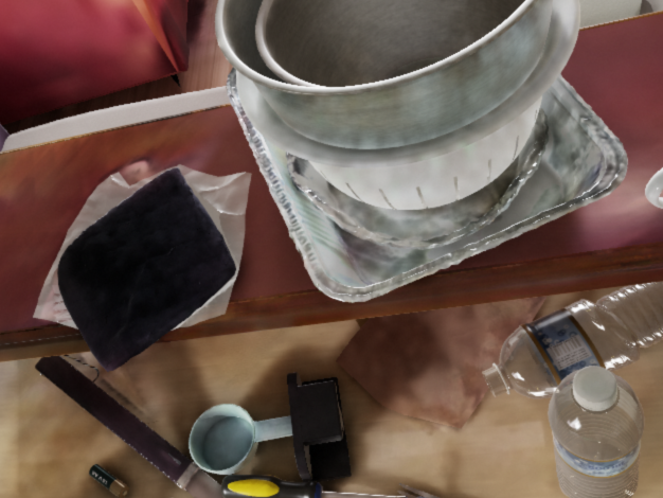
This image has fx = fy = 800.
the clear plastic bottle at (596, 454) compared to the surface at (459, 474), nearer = The clear plastic bottle at (596, 454)
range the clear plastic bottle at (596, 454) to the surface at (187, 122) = 53.3 cm
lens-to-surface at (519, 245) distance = 67.7 cm
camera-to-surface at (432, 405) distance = 78.7 cm
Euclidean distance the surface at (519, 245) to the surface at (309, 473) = 28.7 cm
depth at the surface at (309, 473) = 75.4 cm
